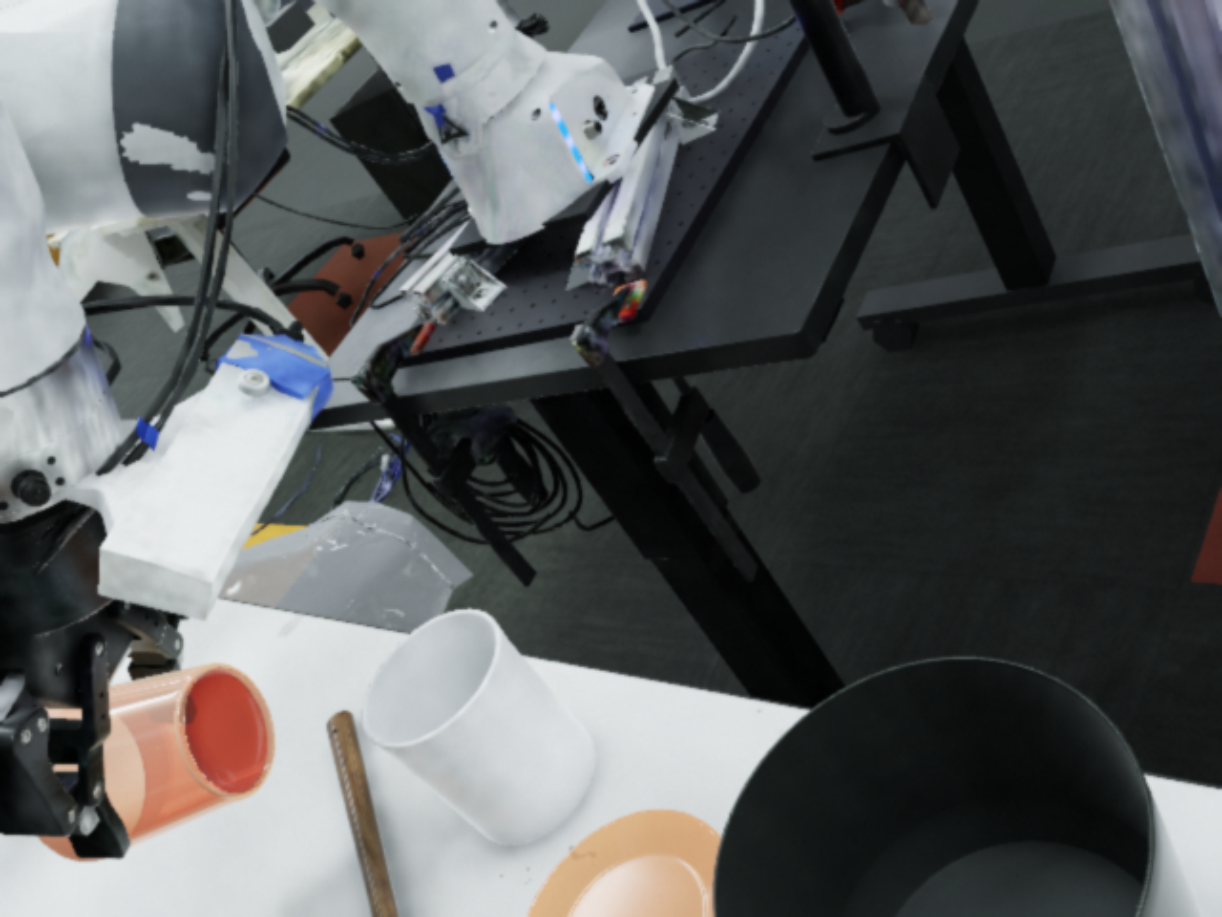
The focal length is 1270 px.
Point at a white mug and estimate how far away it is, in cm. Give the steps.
Pixel: (453, 665)
Endpoints: (397, 644), (567, 815)
Apparent size = √((567 - 397)² + (815 - 644)²) = 241 px
Real size ≈ 10.6 cm
Distance = focal length · real size / apparent size = 1270 · 10.6 / 241 = 55.9 cm
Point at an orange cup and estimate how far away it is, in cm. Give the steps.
Pixel: (207, 749)
Endpoints: (155, 676), (213, 811)
Apparent size = √((213 - 155)² + (811 - 676)²) = 147 px
Real size ≈ 6.2 cm
Distance = focal length · real size / apparent size = 1270 · 6.2 / 147 = 53.6 cm
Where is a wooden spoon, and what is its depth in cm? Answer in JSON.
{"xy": [361, 830], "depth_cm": 60.1}
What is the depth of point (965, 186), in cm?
187.6
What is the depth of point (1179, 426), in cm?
171.7
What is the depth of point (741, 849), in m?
0.391
